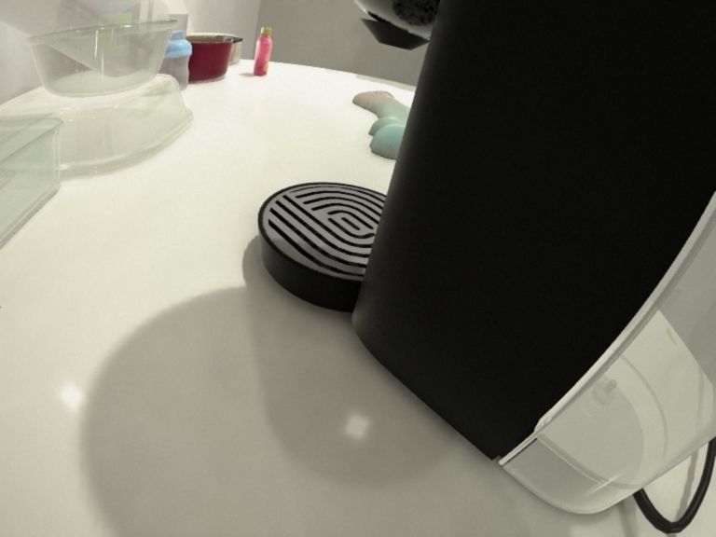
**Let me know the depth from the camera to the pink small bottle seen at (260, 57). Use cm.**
64.2 cm.

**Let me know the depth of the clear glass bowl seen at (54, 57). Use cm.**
19.5 cm.

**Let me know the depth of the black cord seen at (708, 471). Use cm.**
10.2 cm.

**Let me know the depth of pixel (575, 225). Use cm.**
8.4 cm.

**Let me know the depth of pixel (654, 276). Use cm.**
7.1 cm.

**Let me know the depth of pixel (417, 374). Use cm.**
14.8 cm.

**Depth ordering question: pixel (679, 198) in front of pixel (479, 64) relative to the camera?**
Yes.

